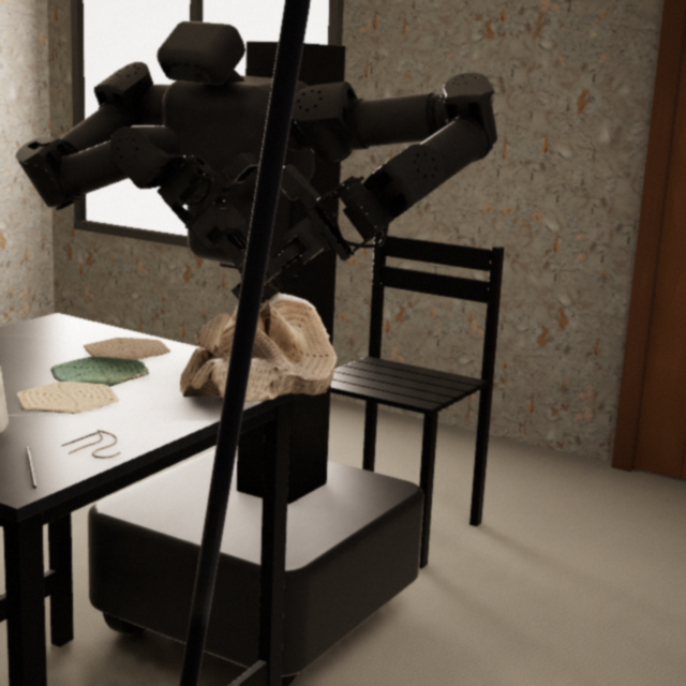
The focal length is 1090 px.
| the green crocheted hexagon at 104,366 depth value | 1.95 m |
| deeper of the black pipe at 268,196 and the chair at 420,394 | the chair |
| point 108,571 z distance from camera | 2.38 m |
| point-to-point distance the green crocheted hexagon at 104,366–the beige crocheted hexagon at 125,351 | 0.11 m |
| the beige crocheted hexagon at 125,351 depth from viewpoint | 2.05 m |
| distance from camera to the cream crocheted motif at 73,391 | 1.79 m |
